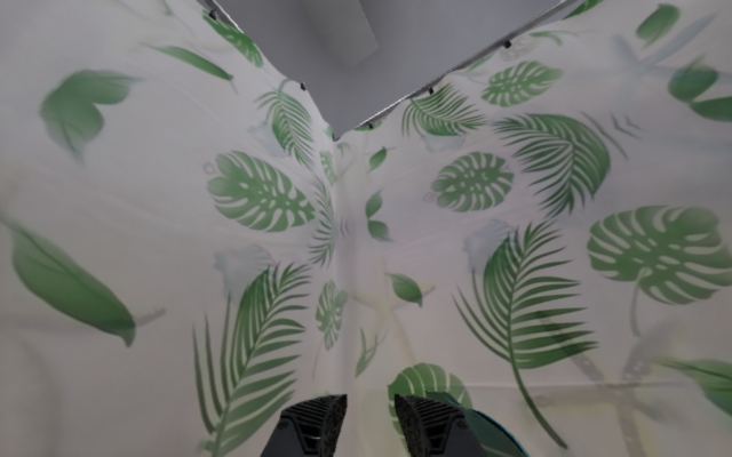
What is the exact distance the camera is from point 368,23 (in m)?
1.346

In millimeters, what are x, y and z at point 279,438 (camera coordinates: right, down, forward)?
(-39, 95, 98)

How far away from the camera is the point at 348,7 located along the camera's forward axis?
123.9cm

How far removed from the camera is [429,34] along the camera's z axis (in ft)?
4.698

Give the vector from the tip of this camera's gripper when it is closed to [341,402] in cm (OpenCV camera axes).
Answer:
(-1.9, -0.7, -1.9)

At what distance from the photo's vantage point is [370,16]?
1.319m

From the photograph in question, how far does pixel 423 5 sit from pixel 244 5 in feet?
3.418

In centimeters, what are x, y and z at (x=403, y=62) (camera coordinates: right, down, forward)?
(26.7, -119.6, 155.3)

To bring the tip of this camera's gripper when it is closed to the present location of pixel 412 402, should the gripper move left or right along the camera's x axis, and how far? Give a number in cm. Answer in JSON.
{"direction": "right", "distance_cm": 2.3}

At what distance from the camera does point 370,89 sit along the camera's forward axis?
5.543 feet

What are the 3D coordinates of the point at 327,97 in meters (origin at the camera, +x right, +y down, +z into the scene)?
(-0.302, -1.034, 1.705)

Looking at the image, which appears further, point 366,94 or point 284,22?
point 366,94

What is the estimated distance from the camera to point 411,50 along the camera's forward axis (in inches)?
58.97

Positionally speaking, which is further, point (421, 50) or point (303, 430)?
point (421, 50)

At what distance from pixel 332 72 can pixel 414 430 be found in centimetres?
191.7

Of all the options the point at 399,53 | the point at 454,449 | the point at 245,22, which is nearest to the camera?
the point at 454,449

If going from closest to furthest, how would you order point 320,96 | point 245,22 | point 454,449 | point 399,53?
point 454,449 → point 245,22 → point 399,53 → point 320,96

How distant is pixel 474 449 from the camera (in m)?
0.092

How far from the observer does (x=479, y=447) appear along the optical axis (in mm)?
93

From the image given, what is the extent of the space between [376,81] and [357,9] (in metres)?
0.441

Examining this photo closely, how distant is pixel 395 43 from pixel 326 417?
6.265ft

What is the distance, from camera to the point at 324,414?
4.41 inches

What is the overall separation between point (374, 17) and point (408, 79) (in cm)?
45.7

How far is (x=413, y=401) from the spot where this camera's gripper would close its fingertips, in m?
0.039

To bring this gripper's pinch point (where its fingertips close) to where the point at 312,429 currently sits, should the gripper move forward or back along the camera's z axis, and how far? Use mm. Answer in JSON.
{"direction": "back", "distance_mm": 52}

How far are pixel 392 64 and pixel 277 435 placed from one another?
76.93 inches

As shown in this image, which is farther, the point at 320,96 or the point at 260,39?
the point at 320,96
